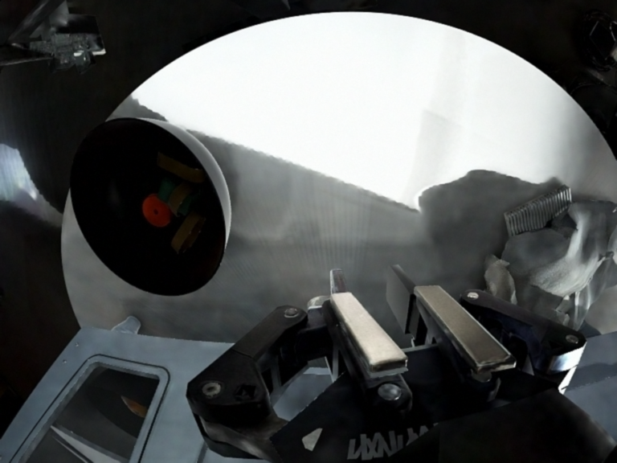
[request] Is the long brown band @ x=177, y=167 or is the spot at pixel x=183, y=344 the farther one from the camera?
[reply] The spot at pixel x=183, y=344.
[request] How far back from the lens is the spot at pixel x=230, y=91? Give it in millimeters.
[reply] 241 mm.
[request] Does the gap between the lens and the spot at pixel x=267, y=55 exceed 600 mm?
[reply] No.
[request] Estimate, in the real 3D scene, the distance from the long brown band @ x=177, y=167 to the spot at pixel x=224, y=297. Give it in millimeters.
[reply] 169 mm.
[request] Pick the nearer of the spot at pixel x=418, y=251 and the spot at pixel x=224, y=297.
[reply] The spot at pixel x=418, y=251.
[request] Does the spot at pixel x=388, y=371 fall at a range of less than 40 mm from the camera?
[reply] No.
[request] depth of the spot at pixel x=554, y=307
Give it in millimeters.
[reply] 230 mm.
